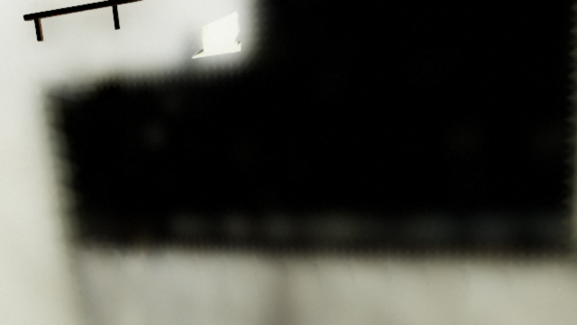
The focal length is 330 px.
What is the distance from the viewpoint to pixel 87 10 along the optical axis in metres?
1.047

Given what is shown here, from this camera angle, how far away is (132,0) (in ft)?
3.296

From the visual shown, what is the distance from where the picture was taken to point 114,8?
102.4 cm

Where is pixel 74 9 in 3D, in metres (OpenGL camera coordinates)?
(-0.674, 0.481, -1.053)

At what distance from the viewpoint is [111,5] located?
102.3cm

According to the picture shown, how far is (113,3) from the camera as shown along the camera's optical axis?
40.15 inches

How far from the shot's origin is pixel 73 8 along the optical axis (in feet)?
3.454

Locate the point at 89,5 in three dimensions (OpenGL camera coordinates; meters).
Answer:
(-0.618, 0.486, -1.039)

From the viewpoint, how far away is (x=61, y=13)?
3.492 ft

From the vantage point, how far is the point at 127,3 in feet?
3.314

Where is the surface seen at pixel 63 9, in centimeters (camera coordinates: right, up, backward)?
(-71.4, 48.5, -106.1)

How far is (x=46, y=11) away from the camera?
42.37 inches
